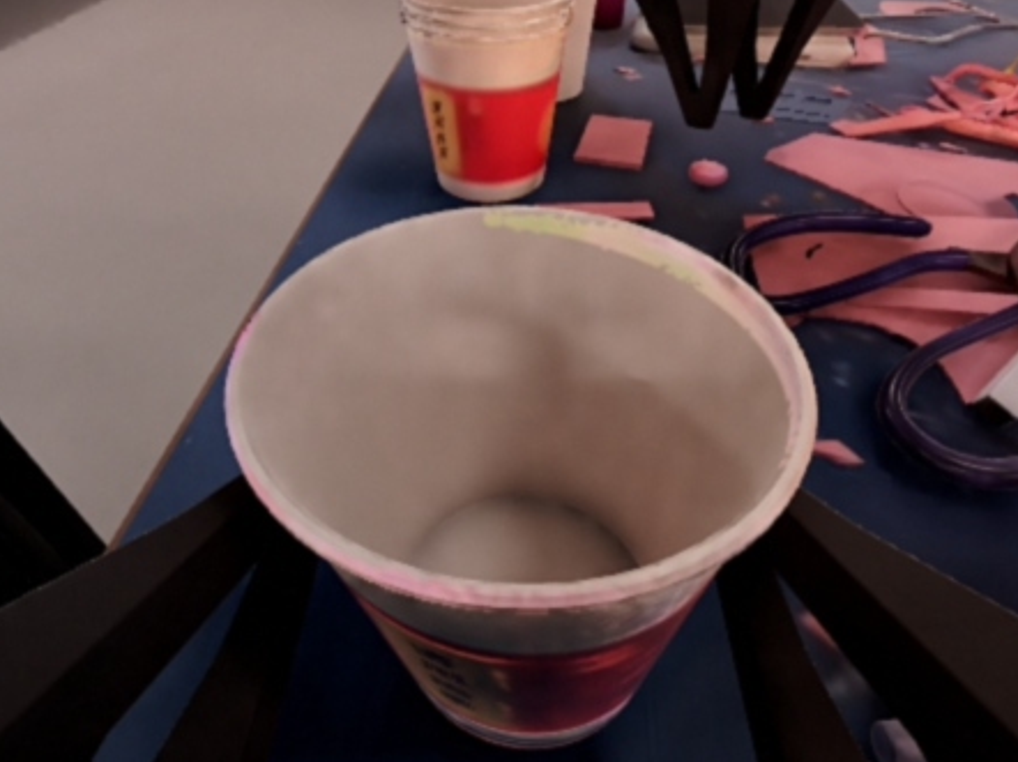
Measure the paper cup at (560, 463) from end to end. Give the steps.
Actual size: about 7.6 cm
Edge pixels: (341, 244), (697, 600)
Apparent size = sqrt((697 - 341)^2 + (600 - 244)^2) = 503 px
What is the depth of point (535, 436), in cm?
14.3
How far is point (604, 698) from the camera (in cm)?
9.9
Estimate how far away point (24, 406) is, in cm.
115.1
